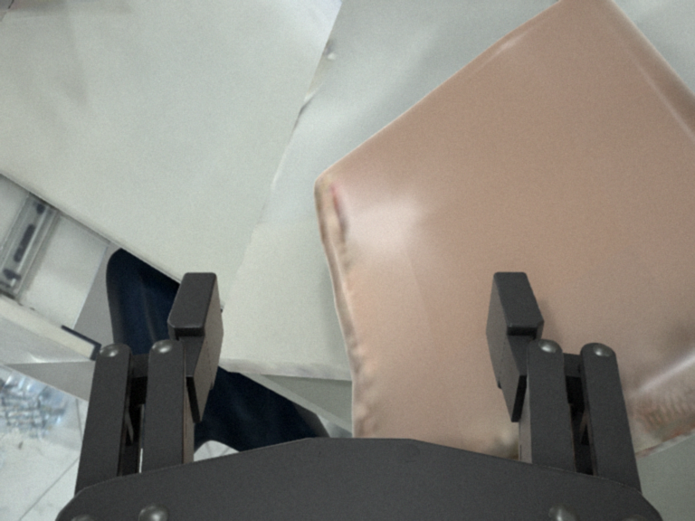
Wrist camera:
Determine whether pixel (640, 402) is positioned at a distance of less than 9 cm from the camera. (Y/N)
N
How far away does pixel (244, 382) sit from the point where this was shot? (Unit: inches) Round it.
about 39 in
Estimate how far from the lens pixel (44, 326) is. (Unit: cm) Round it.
about 70 cm
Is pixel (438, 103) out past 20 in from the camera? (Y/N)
N
